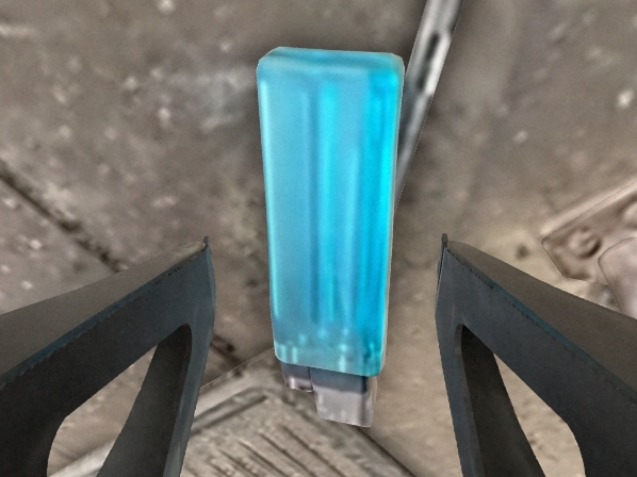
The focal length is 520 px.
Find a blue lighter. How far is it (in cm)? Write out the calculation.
Position in the image: (342, 345)
Edges: (267, 232), (391, 240)
Span in the image = √((391 − 267)² + (240 − 232)²) = 124 px
Real span ≈ 2.3 cm
Distance = focal length × real span ÷ span in the image = 520 × 2.3 ÷ 124 = 9.6 cm
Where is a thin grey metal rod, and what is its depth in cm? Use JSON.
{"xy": [427, 63], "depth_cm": 8.8}
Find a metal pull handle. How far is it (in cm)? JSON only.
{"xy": [620, 224], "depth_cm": 10.9}
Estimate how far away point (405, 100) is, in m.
0.093
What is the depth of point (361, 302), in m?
0.099
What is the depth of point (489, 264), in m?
0.081
